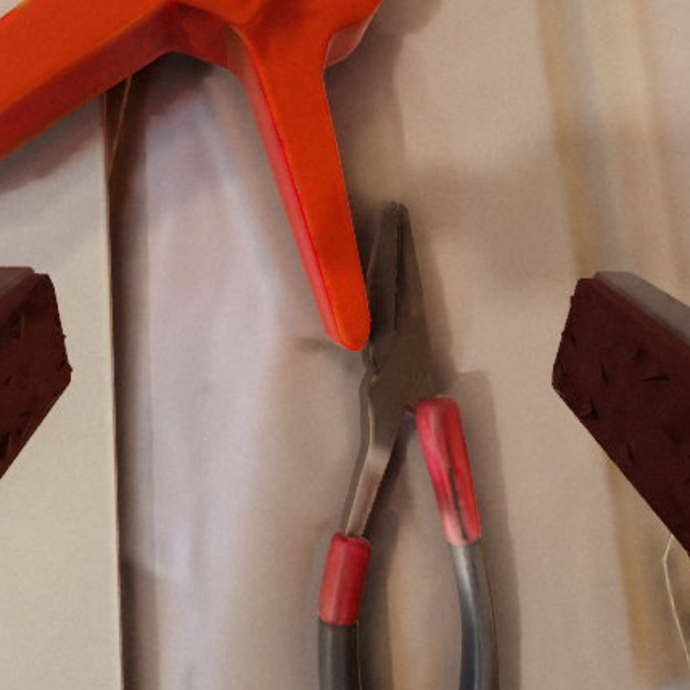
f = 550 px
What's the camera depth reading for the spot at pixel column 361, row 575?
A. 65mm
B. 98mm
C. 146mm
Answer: C.
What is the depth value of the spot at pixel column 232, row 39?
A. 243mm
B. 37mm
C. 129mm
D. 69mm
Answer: C.
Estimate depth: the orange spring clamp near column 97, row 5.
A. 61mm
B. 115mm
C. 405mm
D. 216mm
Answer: B.
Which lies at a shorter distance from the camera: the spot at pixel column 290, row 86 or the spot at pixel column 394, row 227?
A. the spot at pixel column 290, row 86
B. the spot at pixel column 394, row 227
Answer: A.
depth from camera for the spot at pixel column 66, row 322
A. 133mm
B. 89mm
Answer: A.
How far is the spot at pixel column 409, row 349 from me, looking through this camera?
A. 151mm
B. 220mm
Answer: A.
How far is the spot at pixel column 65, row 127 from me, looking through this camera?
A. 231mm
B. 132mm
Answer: B.
